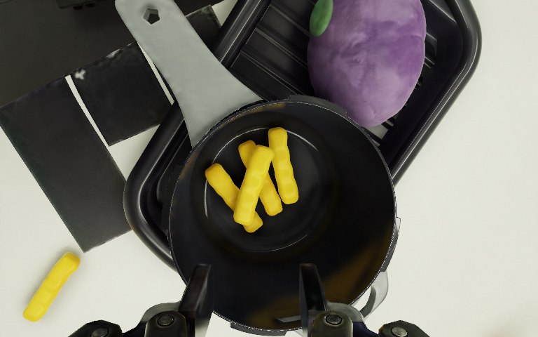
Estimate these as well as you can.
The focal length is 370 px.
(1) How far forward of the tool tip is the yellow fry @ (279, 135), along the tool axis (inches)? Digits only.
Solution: 3.7
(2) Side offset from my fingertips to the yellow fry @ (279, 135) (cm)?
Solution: 1.3 right
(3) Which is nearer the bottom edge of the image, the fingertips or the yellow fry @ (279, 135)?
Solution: The fingertips
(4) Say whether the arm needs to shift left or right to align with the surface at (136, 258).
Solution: left
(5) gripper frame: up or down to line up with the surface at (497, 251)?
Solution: down
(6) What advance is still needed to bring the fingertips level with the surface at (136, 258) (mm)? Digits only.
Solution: 96
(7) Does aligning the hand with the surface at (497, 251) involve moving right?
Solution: Yep
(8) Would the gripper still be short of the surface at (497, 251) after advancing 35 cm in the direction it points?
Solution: Nope
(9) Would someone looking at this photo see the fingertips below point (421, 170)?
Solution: Yep
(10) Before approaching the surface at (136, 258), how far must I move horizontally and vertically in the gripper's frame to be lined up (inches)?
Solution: 3.5 left, 1.4 down
